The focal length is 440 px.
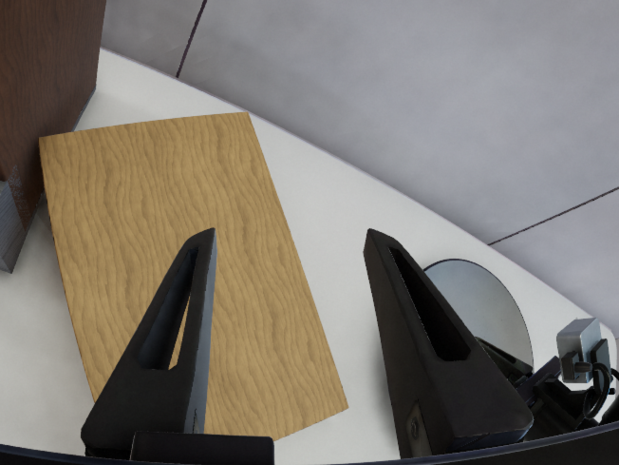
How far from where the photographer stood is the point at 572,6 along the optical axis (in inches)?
9.34

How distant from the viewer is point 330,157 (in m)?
0.44

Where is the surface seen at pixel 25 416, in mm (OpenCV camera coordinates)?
(-195, 126, 241)

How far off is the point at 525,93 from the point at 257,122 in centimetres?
24.5

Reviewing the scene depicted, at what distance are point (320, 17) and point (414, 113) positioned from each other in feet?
0.39

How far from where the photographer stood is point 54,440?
24.5 cm

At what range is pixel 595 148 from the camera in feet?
1.10

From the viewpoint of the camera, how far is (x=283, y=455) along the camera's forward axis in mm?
319

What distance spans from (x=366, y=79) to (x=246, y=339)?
230 mm

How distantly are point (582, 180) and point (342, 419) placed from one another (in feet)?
1.05

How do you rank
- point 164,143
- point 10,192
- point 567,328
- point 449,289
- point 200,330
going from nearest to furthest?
1. point 200,330
2. point 10,192
3. point 164,143
4. point 567,328
5. point 449,289

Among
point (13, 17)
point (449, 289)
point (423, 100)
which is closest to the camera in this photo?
point (13, 17)

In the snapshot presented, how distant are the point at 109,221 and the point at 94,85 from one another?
0.17 m

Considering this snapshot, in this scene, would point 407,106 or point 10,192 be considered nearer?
point 10,192

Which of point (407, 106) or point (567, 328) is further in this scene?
point (407, 106)

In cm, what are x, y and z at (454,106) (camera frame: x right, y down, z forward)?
(12.3, -10.6, 35.2)

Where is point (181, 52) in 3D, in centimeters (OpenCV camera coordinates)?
(-11.1, -16.3, 36.4)

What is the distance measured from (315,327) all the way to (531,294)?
0.39 metres

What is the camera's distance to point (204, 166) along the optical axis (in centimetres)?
28.3

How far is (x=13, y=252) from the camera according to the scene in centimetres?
26.0

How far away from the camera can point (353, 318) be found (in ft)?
1.29

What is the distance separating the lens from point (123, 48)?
1.206ft

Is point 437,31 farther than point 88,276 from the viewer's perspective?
Yes
